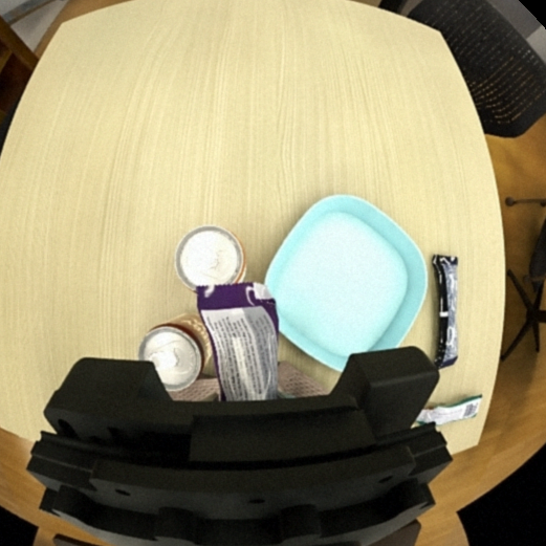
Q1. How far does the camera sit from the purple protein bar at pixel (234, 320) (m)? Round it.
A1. 0.14

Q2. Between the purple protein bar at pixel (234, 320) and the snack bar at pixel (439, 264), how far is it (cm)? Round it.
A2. 31

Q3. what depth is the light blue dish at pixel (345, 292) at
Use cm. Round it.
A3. 31

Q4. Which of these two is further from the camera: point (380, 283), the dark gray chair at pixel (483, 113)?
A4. dark gray chair at pixel (483, 113)

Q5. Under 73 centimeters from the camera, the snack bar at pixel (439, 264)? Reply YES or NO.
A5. YES.

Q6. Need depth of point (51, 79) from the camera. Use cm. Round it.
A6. 29

